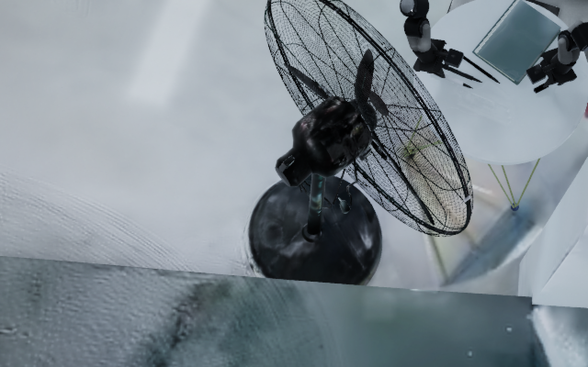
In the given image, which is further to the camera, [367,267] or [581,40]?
[367,267]

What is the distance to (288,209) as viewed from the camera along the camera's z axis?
476.3cm

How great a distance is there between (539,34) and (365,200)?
2.890 ft

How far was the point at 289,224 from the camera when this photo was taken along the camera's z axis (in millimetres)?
4741

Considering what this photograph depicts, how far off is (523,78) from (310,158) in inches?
33.10

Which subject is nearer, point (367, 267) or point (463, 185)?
point (463, 185)

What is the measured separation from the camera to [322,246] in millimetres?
4718

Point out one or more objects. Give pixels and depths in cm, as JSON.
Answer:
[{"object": "grey green notebook", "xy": [500, 46], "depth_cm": 424.8}, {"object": "black pedestal fan", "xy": [295, 250], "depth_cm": 471.6}]

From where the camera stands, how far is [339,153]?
12.174 ft

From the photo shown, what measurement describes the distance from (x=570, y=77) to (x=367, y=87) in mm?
744

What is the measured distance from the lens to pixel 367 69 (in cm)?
357.6

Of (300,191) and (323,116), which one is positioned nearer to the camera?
(323,116)

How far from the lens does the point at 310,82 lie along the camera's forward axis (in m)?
3.954

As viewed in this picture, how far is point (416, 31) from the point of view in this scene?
4.049m

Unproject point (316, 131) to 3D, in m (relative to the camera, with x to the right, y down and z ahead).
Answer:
(0.056, -0.129, 3.698)

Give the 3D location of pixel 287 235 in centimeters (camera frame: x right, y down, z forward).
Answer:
(-2.2, 16.5, 473.0)

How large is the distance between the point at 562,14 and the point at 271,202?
112.0 centimetres

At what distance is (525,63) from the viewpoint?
4233mm
